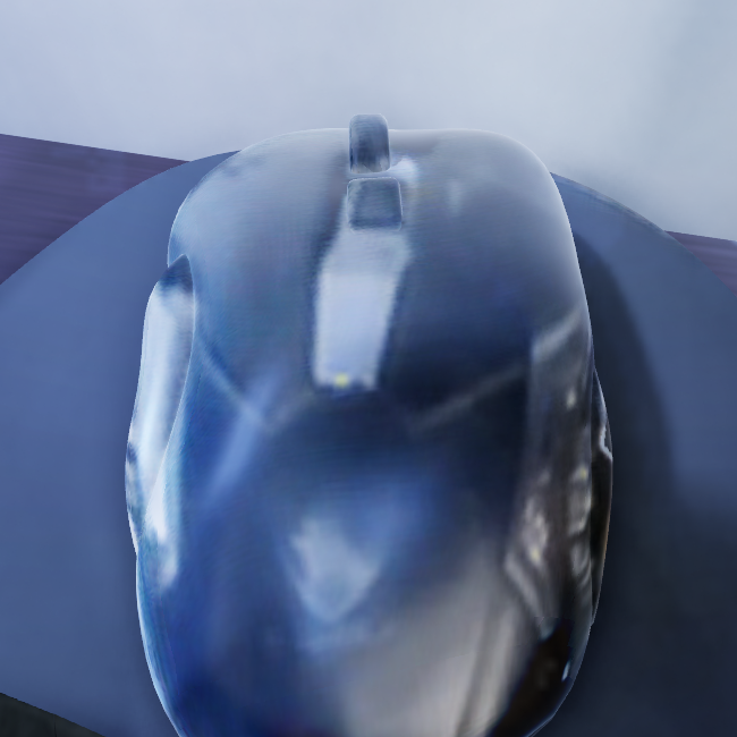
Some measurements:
Operator: Measure how far the computer mouse at pixel (314, 363) and the point at (304, 228) are from each other. Round it. Tell me briefly.
Robot: 0.02 m or so.
Operator: Say whether the point at (403, 600) sits closer to the lens than the point at (85, 494) does. Write 1 for yes and 0 for no.
Robot: 1
Operator: By how much does the camera's distance to the point at (35, 407) exceed its distance to the point at (572, 465)? Round it. Tell me briefly.
Robot: Roughly 0.04 m.
Operator: what is distance between the point at (572, 465) and the point at (35, 407)
Round it. Answer in a sentence.
Robot: I'd say 0.10 m.
